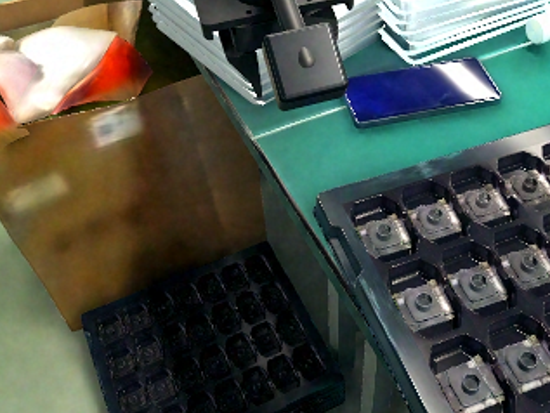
<question>depth from camera for the dark blue phone at x=429, y=80</question>
<answer>approximately 739 millimetres</answer>
<question>How far does the camera sit from the spot at x=240, y=380?</question>
<answer>approximately 1242 millimetres</answer>
<question>Compute the depth difference, the spot at x=47, y=122 minus the spot at x=386, y=242.</question>
<answer>approximately 483 millimetres</answer>
<question>depth of the spot at x=391, y=387</question>
<answer>approximately 1148 millimetres</answer>
<question>Which of the spot at x=535, y=122 and the spot at x=469, y=252 is at the greater distance from the camera?</question>
<answer>the spot at x=535, y=122</answer>
